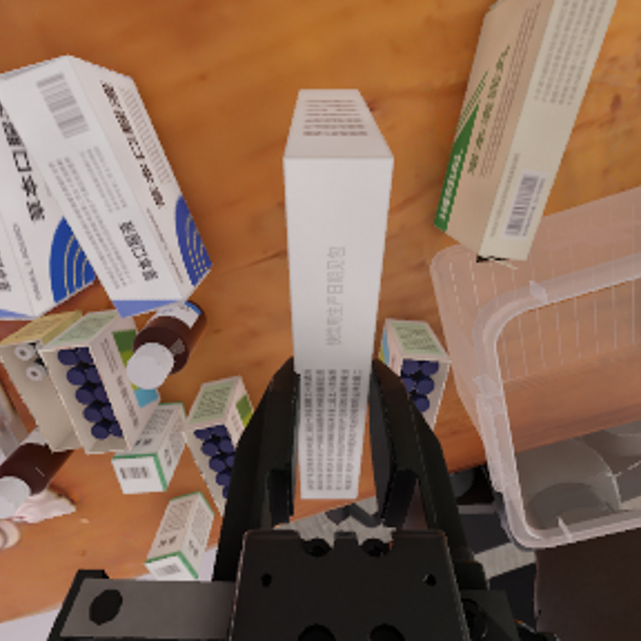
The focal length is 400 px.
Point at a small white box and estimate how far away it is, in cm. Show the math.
Pixel: (134, 468)
Endpoints: (131, 493), (169, 402)
Size in pixels = √((169 - 131)² + (493 - 402)²) = 99 px
Physical size ≈ 8.7 cm
Depth = focal length × physical size / size in pixels = 400 × 8.7 / 99 = 35.2 cm
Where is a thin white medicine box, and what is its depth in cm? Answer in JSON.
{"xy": [334, 386], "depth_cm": 13.7}
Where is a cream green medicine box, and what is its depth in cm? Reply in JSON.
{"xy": [566, 36], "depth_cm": 20.3}
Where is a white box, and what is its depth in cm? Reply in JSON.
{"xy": [96, 125], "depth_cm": 22.9}
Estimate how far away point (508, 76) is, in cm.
23.5
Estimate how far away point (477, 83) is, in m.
0.28
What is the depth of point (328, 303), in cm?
11.6
